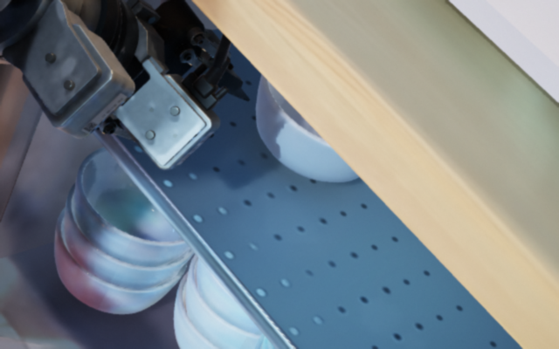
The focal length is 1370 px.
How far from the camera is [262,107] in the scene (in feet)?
3.207

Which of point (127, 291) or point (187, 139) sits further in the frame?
point (127, 291)

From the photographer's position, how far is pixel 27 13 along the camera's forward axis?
692 millimetres

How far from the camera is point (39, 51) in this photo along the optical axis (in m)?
0.690

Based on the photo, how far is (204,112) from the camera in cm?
77.5

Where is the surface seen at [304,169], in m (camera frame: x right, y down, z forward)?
(0.018, -0.003, 0.978)

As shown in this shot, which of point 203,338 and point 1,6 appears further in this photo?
point 203,338

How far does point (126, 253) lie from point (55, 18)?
0.402m

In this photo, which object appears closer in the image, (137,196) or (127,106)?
(127,106)

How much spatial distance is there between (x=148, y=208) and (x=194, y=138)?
1.253 feet

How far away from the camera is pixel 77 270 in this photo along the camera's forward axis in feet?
3.578

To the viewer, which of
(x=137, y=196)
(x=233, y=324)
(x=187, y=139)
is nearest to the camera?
(x=187, y=139)

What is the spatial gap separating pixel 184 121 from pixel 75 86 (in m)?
0.110

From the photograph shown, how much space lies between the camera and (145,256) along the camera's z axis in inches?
42.10

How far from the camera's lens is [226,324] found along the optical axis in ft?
3.493

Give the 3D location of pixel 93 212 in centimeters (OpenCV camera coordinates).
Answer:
(-14.3, 2.9, 105.7)

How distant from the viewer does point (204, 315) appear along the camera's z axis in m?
1.075

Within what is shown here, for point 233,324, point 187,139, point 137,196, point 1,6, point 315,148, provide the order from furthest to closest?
point 137,196 → point 233,324 → point 315,148 → point 187,139 → point 1,6

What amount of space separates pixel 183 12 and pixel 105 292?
0.348 m

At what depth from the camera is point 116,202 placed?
114.2 cm

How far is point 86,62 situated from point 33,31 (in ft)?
0.127

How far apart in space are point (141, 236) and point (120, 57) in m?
0.384

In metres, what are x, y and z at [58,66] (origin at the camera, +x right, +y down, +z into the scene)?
(-0.110, -0.054, 0.682)
